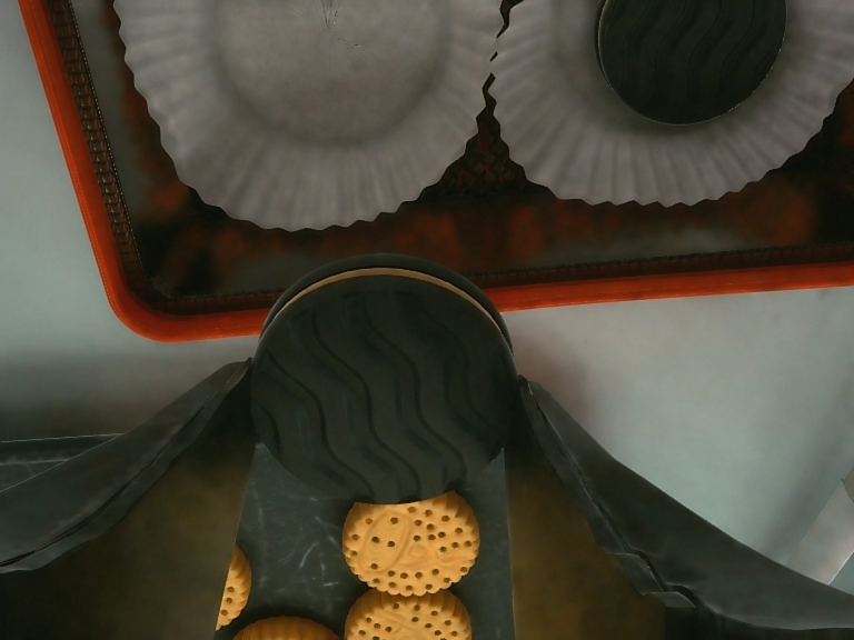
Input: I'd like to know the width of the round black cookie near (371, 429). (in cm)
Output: The physical width of the round black cookie near (371, 429) comes out to 4.4 cm.
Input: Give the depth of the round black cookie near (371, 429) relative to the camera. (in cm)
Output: The round black cookie near (371, 429) sits 14.3 cm from the camera.
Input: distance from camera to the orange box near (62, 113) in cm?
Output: The image puts the orange box near (62, 113) at a depth of 16.7 cm.
